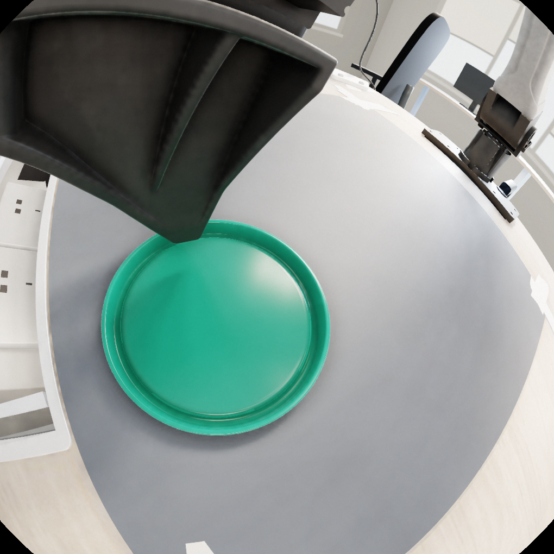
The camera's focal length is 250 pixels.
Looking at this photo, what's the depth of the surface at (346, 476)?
Approximately 76mm

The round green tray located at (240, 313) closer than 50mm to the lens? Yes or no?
No

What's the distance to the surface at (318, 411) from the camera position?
Approximately 89mm

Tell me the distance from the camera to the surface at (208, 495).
Approximately 64mm

